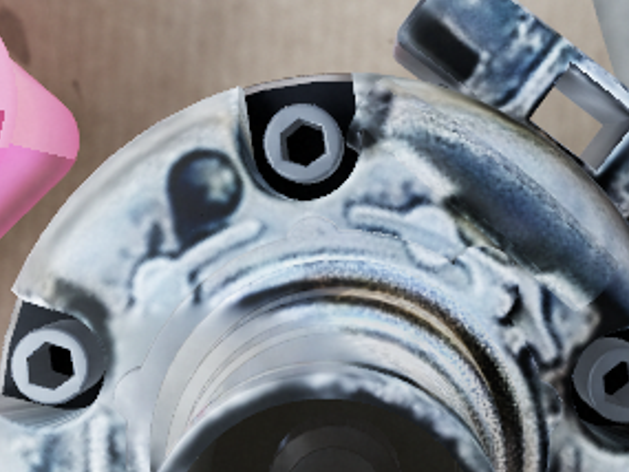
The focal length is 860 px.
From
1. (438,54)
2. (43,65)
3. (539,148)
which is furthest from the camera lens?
(43,65)

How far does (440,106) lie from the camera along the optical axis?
13.6 centimetres

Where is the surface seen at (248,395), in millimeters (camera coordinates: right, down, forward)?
(-7, 17, 92)

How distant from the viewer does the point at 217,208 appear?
0.446 feet

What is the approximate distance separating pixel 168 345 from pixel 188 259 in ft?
0.045

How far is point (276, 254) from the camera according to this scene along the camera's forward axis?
13.3 centimetres

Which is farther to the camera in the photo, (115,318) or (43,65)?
(43,65)

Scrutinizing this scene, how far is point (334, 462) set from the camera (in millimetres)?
106

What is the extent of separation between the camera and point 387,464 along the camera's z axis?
4.42 inches

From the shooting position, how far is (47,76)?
32.0cm

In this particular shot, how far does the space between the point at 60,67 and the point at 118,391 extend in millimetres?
213

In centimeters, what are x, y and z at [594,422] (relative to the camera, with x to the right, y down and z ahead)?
(4.8, 3.2, 14.6)

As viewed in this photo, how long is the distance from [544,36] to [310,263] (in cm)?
6.5

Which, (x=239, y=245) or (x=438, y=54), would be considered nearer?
(x=239, y=245)

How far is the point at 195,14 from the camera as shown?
316 mm

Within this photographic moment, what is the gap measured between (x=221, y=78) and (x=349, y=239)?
0.197 meters

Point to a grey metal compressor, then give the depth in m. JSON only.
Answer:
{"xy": [237, 345], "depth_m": 0.122}

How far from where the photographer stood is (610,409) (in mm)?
136
